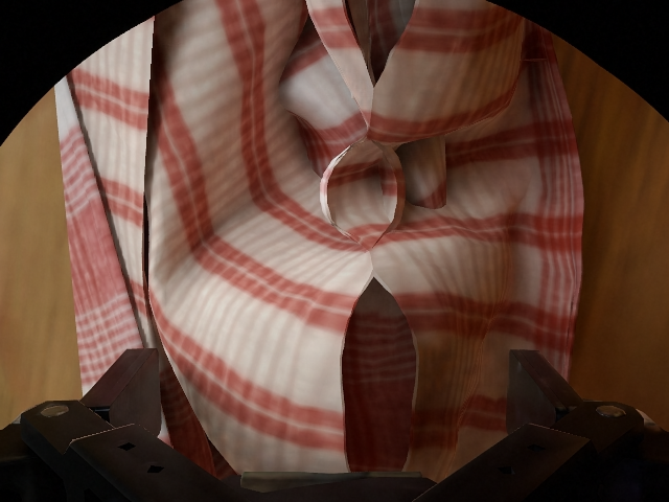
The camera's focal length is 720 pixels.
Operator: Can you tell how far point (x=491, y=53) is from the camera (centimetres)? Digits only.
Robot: 16.9
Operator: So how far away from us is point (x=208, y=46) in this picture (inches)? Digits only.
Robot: 6.8
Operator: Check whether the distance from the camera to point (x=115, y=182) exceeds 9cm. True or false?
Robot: true
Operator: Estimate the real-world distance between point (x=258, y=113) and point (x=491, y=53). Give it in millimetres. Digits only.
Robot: 62
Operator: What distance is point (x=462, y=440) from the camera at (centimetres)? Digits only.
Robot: 21.1
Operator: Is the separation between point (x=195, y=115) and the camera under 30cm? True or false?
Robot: true
